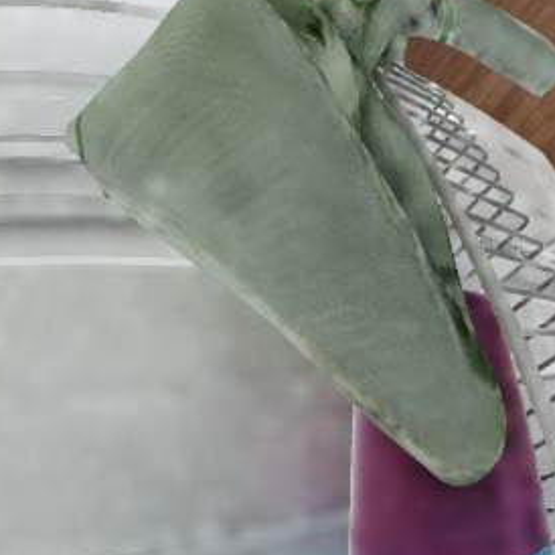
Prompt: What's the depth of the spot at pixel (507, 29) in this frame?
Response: 13.0 cm

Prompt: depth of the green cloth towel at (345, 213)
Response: 8.6 cm

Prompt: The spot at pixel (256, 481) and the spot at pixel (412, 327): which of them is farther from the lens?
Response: the spot at pixel (256, 481)

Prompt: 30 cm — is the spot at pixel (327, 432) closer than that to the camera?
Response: yes

